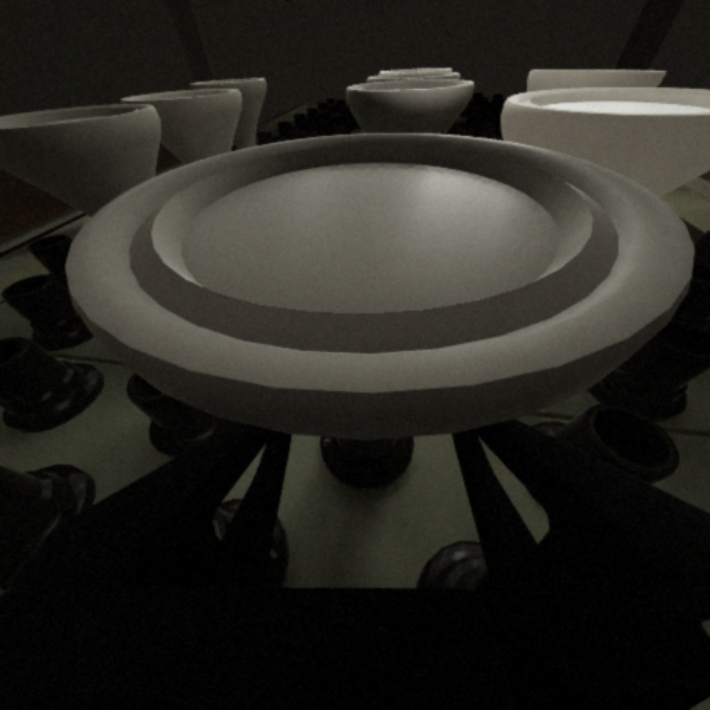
range to pixel (250, 572) - 81 mm.
range to pixel (160, 101) - 252 mm.
range to pixel (459, 444) - 103 mm.
range to pixel (455, 463) - 165 mm.
range to pixel (633, 613) - 46 mm.
